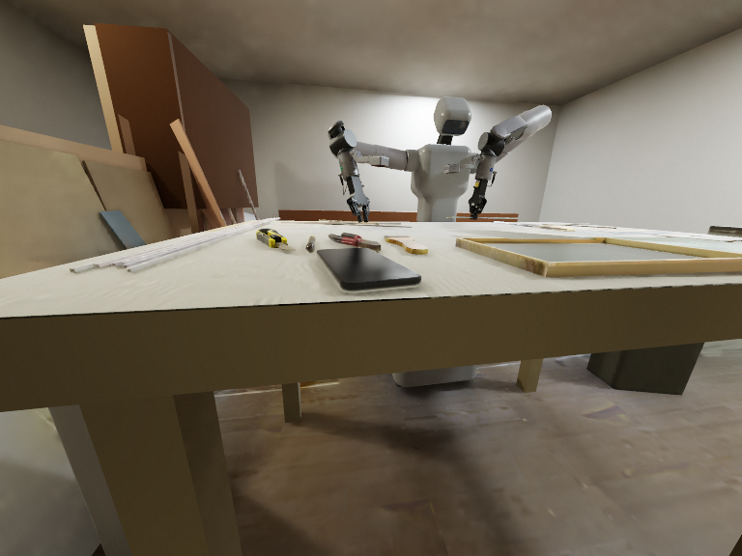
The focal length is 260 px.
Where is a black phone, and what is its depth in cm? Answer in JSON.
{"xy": [377, 268], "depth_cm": 26.0}
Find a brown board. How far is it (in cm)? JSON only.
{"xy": [214, 214], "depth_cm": 156.6}
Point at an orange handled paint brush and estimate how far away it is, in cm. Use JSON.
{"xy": [418, 249], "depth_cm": 38.8}
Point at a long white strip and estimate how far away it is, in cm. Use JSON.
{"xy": [136, 268], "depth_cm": 27.1}
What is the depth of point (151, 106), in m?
1.36
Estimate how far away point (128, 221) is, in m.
1.25
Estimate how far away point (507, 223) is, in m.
1.13
